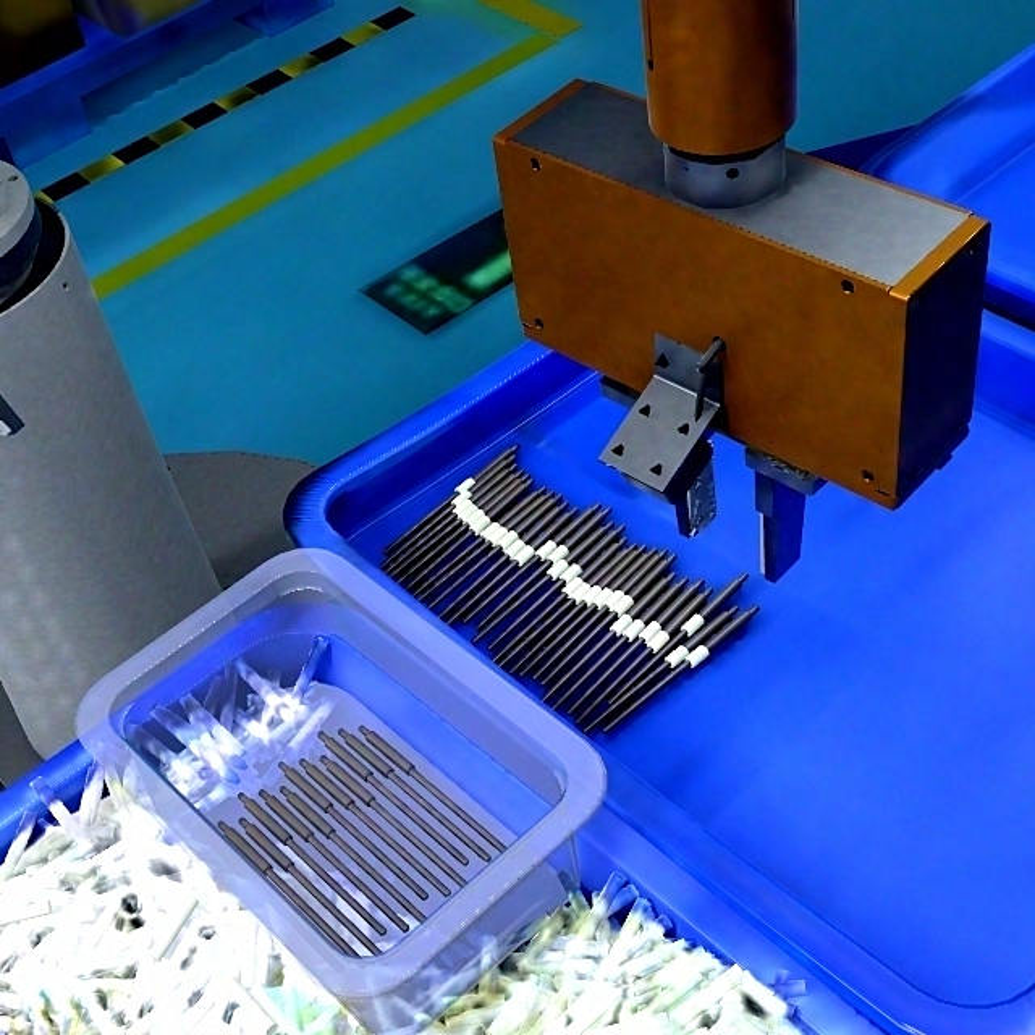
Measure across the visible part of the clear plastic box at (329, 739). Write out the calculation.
True span ≈ 17.6 cm
Endpoints: (201, 608), (525, 940)
Span in pixels = √((525 - 201)² + (940 - 608)²) = 464 px
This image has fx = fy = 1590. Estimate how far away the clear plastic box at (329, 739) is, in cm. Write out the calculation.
Distance = focal length · true span / span in pixels = 1590 · 17.6 / 464 = 60.3 cm
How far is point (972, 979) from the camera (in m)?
0.533
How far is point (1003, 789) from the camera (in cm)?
58.9
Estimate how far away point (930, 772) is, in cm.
60.0
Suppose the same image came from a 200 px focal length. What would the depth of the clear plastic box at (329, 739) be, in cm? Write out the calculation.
Distance = focal length · true span / span in pixels = 200 · 17.6 / 464 = 7.6 cm
